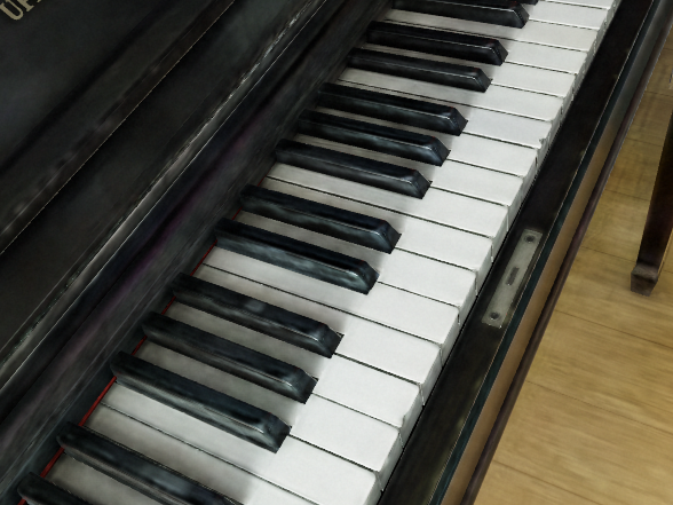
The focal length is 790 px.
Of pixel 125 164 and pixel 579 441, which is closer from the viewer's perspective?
pixel 125 164

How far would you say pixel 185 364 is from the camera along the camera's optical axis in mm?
403

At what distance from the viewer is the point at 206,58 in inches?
16.53

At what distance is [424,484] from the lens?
36.3cm

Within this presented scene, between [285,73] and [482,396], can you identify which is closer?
[482,396]

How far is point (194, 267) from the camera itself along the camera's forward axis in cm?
43.9

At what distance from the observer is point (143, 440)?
380 millimetres

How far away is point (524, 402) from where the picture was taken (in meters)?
1.173

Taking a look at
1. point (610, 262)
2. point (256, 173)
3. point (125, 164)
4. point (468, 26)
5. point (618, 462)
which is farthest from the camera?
point (610, 262)

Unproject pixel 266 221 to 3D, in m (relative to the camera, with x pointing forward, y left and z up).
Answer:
(0.456, 0.041, 0.018)

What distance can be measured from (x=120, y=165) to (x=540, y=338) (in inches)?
10.16

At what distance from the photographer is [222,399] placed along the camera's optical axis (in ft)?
1.219

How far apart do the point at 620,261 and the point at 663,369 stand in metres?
0.204

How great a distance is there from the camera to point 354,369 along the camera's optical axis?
383mm

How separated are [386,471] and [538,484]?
31.79 inches

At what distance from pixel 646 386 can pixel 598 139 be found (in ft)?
2.578

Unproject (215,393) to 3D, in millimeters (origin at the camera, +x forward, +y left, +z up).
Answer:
(374, 57, -67)
